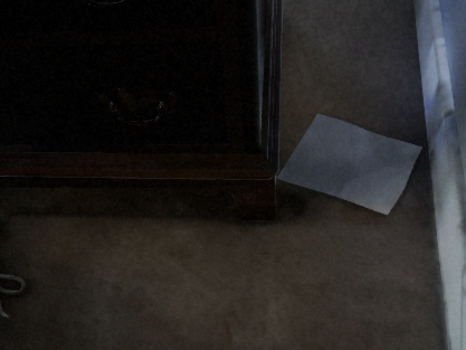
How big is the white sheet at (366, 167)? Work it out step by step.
Physical span ≈ 17.1 cm
Edges: (297, 145), (406, 181)
Span in the image = √((406 − 297)² + (181 − 145)²) = 115 px
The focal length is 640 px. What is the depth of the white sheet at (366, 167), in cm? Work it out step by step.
Depth = focal length × physical span / span in the image = 640 × 17.1 / 115 = 95.2 cm
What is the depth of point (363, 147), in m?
0.983
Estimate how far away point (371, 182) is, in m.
0.927
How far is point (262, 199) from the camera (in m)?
0.876
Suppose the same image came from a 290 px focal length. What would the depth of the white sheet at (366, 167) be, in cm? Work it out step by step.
Depth = focal length × physical span / span in the image = 290 × 17.1 / 115 = 43.1 cm
